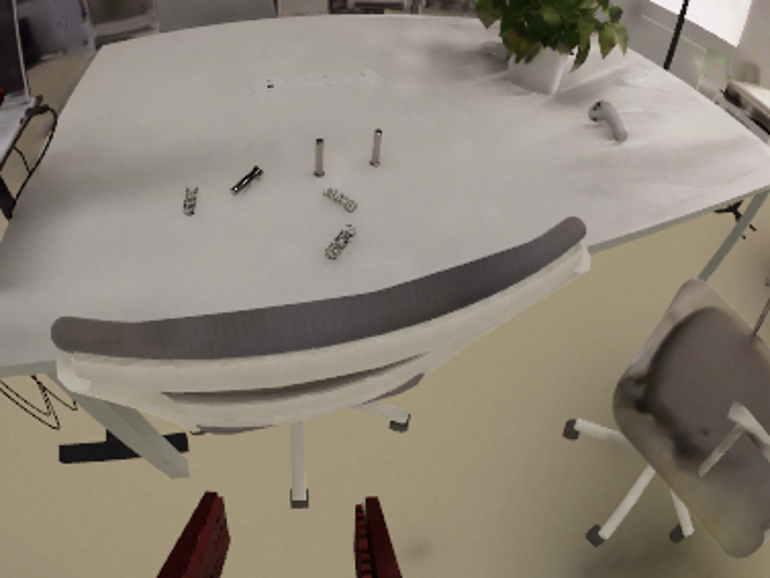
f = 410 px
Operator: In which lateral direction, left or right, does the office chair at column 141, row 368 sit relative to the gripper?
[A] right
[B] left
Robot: [B]
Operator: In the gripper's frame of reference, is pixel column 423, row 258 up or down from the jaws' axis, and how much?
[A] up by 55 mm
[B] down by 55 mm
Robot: [A]
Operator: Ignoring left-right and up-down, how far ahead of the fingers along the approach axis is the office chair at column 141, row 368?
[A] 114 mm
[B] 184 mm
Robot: [A]
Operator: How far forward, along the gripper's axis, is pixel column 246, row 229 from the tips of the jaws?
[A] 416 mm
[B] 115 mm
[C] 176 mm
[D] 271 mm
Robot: [A]
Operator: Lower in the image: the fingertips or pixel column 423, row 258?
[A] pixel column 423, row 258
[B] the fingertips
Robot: [B]
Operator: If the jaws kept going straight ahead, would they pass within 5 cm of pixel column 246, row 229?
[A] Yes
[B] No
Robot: [B]
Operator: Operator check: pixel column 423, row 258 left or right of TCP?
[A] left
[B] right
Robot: [B]
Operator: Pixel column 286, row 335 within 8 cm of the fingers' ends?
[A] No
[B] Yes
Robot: [A]
